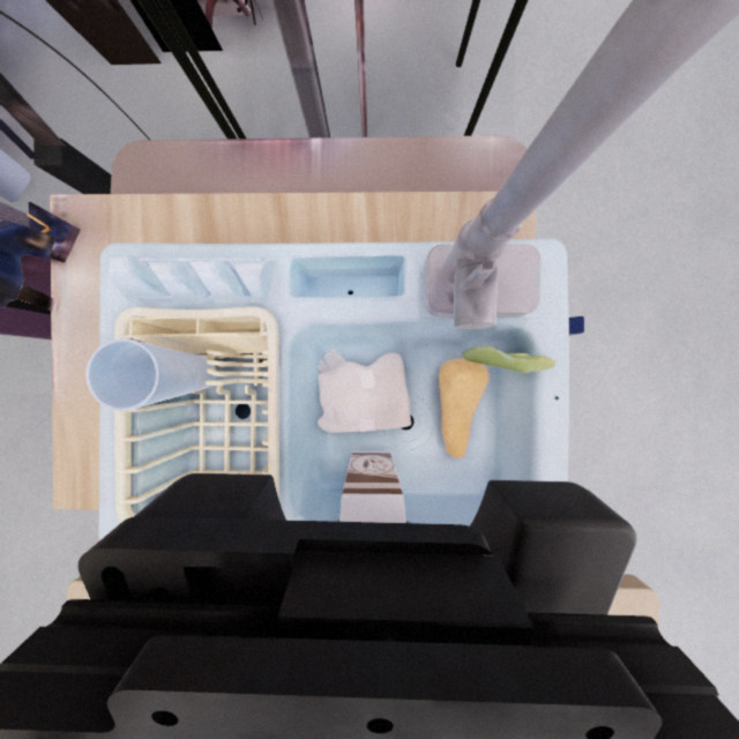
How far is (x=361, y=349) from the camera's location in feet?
0.78

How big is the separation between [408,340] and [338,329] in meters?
0.07

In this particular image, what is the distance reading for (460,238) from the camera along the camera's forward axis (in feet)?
0.43

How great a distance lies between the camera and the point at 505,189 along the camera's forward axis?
3.68 inches

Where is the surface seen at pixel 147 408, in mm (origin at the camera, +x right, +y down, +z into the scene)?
(-188, 33, 189)

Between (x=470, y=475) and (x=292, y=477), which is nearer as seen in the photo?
(x=292, y=477)

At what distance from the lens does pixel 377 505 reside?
0.14 metres

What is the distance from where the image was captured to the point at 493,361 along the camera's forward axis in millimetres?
179

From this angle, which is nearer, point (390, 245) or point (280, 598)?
point (280, 598)

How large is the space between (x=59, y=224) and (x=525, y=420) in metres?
0.55

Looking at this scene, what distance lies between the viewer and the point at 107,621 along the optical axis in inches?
1.16

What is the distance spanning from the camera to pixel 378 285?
22.1 centimetres

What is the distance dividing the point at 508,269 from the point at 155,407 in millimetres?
314

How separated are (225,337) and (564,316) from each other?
0.907 feet

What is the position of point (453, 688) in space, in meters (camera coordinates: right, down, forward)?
(0.008, 0.029, 0.020)

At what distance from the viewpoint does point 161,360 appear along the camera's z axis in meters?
0.15

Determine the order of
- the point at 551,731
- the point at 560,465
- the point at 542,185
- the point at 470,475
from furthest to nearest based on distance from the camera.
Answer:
the point at 470,475
the point at 560,465
the point at 542,185
the point at 551,731

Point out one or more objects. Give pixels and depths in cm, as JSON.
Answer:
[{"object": "blue clamp", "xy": [56, 233], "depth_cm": 26.5}, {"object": "gray toy faucet knob", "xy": [470, 300], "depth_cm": 13.2}, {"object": "gray toy faucet spout", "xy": [606, 83], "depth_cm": 5.5}, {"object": "blue cup", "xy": [119, 371], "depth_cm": 16.6}, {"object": "pale pink cloth", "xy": [343, 386], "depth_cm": 22.6}, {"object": "yellow dish rack", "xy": [134, 322], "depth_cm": 18.3}]
